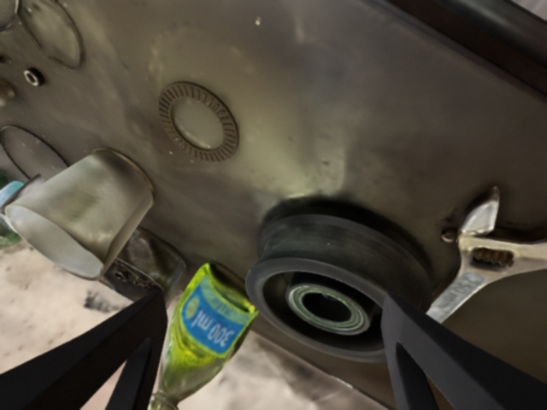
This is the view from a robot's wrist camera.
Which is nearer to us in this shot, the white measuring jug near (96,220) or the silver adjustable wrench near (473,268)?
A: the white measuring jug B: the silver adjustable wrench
B
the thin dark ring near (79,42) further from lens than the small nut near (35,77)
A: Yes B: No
B
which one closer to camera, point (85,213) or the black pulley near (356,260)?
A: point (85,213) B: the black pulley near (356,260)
B
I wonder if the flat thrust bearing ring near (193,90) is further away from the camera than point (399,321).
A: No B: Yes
B
